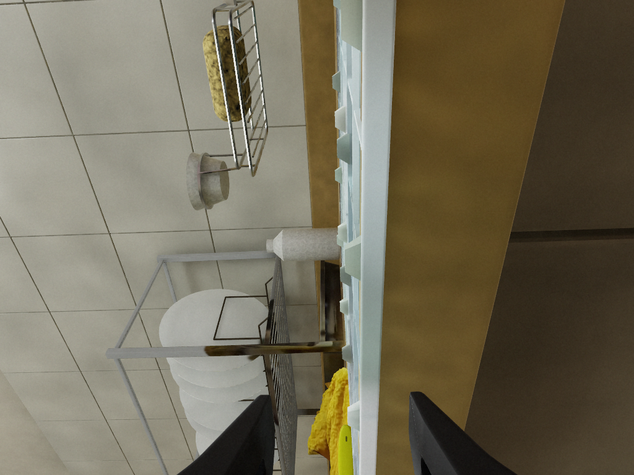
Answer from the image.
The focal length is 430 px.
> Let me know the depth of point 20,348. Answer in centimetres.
102.9
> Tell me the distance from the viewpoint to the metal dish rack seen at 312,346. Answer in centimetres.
62.0
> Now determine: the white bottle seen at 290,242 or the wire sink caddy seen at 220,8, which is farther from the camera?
white bottle
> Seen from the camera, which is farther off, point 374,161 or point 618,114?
point 618,114
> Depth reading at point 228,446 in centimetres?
7.9
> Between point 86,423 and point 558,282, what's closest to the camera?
point 558,282
